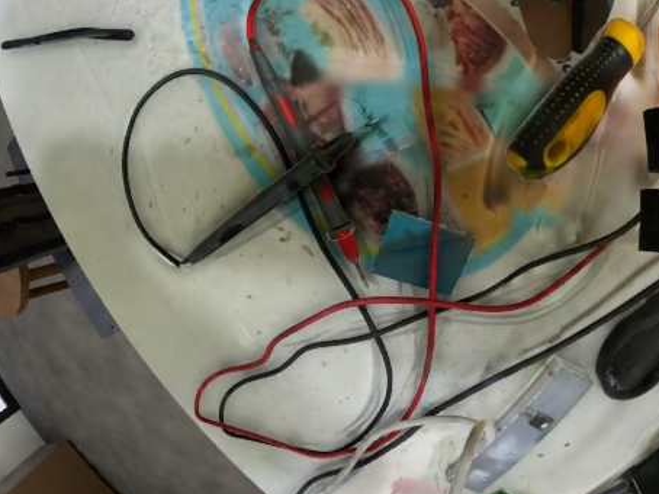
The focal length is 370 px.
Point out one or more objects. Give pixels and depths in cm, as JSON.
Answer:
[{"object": "black test probe", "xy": [298, 175], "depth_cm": 16.5}, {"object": "silver metal bar", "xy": [523, 436], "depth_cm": 19.3}, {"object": "yellow black screwdriver", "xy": [565, 132], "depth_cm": 13.4}]

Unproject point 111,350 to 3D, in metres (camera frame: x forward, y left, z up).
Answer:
(1.251, 0.857, -0.438)

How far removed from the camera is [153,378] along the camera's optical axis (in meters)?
1.245

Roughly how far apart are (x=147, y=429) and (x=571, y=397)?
1.658 m

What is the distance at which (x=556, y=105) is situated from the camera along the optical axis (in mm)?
136

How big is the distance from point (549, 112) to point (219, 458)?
5.249 feet

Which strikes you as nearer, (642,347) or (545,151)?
(545,151)

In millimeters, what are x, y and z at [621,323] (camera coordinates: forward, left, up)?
(177, -183, -52)

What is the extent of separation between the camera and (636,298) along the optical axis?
14.7 cm

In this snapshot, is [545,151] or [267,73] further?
[267,73]

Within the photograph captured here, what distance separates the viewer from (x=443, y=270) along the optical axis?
7.31 inches

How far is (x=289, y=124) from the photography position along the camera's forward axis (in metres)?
0.169

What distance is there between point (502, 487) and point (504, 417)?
0.285 feet

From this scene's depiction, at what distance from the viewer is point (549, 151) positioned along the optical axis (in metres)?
0.139

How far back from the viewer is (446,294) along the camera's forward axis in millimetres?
189

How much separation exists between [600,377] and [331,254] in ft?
0.625

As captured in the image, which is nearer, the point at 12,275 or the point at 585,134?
the point at 585,134

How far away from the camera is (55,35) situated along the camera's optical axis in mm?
172
